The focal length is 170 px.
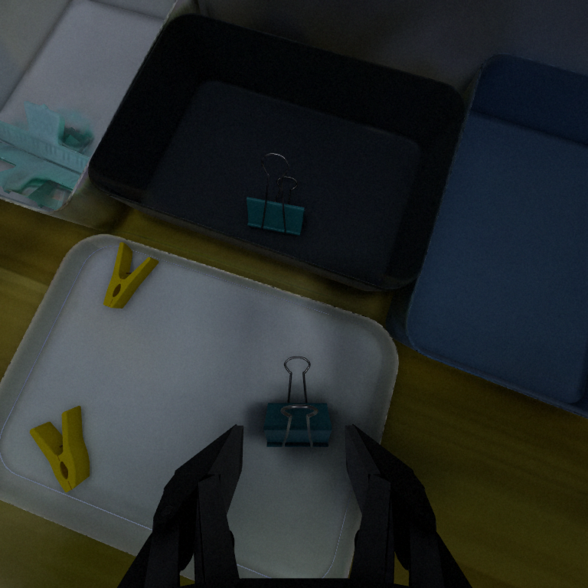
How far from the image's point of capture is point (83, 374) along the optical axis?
15.4 centimetres

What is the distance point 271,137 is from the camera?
18.3 centimetres

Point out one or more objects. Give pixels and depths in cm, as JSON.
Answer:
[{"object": "yellow plastic clip", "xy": [123, 282], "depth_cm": 15.4}, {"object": "mint green clip", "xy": [35, 187], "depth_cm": 15.7}, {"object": "dark gray box", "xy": [183, 146], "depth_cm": 18.2}, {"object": "teal binder clip", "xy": [279, 421], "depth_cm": 13.1}]

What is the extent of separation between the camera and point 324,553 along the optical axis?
0.444 ft

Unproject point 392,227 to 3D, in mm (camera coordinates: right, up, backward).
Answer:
(96, 65, -169)

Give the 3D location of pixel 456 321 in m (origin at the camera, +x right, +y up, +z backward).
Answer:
(0.148, -0.025, -0.157)

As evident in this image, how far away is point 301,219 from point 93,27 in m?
0.348

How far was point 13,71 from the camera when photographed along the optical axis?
0.189 m

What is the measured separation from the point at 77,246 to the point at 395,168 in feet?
1.027

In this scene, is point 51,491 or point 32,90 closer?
point 51,491

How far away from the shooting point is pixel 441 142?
0.505 ft

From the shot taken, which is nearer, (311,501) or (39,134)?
(311,501)

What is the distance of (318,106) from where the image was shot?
0.184 m

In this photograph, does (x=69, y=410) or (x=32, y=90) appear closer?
(x=69, y=410)

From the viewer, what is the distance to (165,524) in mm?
62

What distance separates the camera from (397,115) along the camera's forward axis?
0.169 metres

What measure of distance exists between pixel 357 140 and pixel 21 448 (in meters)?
0.417

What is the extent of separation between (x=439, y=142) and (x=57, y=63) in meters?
0.422
